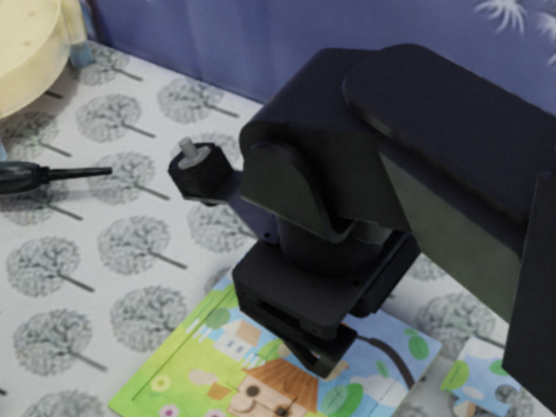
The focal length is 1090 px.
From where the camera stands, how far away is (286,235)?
560 millimetres

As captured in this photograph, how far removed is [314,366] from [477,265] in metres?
0.242

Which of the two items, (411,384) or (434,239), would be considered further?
(411,384)

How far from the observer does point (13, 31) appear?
805mm

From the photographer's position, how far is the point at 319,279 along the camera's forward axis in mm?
570

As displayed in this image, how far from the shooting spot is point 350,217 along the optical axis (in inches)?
20.03

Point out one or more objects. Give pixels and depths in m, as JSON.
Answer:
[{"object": "puzzle board", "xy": [159, 386], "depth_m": 0.673}]

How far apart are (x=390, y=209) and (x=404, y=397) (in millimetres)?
201

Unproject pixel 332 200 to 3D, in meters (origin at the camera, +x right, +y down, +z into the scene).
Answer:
(0.025, -0.004, 0.508)

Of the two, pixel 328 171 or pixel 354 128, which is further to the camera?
pixel 328 171

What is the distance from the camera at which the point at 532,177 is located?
372 millimetres

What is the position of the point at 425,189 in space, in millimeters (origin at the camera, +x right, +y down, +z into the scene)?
(56, -7, 414)

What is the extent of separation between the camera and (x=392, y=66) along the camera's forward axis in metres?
0.466

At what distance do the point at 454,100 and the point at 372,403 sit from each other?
27.2 cm

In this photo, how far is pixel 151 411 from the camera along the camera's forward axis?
0.663m

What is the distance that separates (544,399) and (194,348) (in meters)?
0.366

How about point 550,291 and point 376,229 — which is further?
point 376,229

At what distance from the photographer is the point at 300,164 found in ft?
1.619
